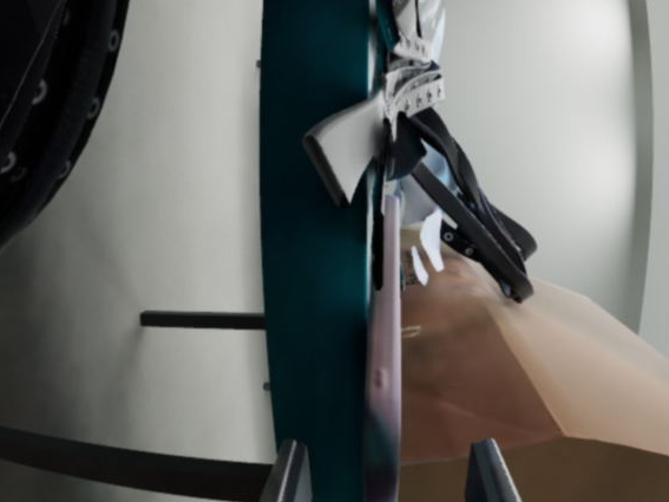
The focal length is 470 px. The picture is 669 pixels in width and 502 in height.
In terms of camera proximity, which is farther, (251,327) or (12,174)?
(251,327)

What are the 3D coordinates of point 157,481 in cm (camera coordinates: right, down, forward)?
(-23.7, 29.0, 52.8)

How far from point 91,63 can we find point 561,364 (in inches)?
13.15

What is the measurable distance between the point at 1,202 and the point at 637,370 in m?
0.480

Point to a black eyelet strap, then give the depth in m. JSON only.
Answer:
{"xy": [376, 255], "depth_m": 0.146}

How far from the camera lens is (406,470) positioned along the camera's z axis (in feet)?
0.698

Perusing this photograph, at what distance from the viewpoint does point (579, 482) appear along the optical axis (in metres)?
0.216

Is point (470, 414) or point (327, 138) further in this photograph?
point (470, 414)

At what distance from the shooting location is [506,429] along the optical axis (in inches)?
8.63

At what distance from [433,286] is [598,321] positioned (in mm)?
257

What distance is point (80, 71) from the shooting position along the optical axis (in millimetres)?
140

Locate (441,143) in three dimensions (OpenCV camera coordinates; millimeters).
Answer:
(80, -82, 343)

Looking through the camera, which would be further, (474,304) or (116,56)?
(474,304)

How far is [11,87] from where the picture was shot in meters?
0.087

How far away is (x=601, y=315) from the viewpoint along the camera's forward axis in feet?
1.892

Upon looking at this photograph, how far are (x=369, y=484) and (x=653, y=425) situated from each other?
0.240 metres

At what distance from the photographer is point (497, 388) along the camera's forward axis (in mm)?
259

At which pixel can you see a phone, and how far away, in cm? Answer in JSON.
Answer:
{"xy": [385, 439], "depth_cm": 11.2}

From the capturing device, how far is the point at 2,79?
0.084 meters
